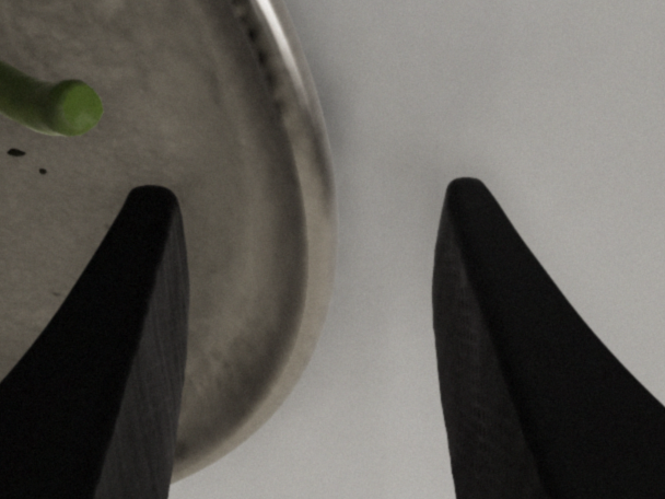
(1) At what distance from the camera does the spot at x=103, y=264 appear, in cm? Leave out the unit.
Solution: 10.9
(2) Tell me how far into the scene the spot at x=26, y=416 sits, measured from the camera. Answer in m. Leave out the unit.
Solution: 0.089
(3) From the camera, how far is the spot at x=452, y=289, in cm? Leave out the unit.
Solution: 11.7
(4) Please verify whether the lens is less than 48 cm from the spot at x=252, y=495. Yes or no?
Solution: yes
